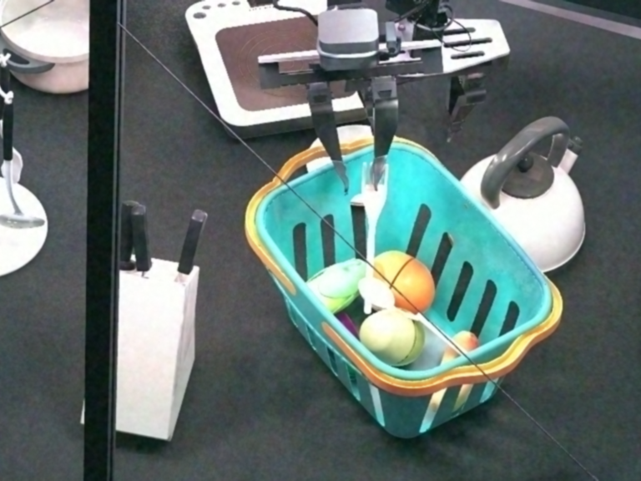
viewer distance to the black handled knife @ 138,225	8 feet
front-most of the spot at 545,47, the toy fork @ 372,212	the toy fork @ 372,212
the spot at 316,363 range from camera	9 feet
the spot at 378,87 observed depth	8 feet
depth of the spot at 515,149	9 feet
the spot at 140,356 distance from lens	8 feet
